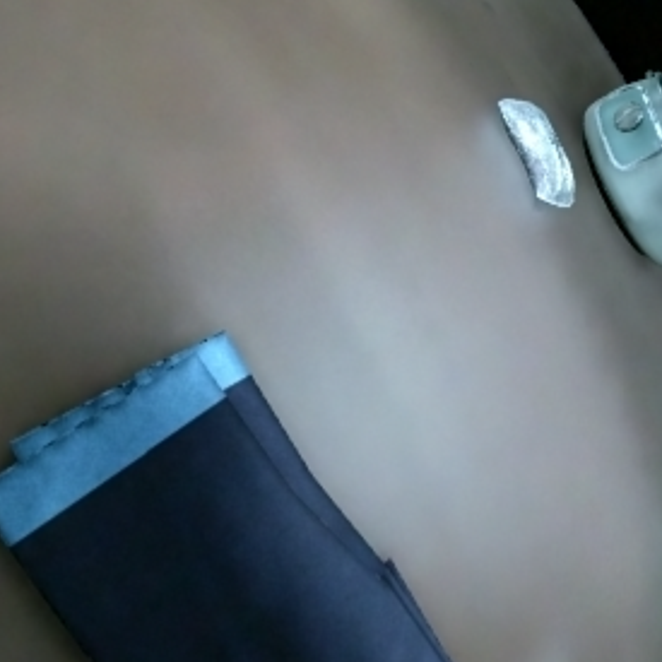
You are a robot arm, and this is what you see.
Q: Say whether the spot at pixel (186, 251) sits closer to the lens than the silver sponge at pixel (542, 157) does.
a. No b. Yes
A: b. Yes
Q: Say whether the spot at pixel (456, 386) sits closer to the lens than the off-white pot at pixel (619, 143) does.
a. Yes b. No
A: a. Yes
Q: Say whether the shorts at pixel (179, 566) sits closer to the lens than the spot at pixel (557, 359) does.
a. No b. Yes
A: b. Yes
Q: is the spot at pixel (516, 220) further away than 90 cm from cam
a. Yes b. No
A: b. No
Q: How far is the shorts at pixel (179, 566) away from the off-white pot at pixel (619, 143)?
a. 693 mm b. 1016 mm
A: a. 693 mm
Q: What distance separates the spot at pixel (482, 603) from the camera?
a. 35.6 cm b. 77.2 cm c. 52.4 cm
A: a. 35.6 cm
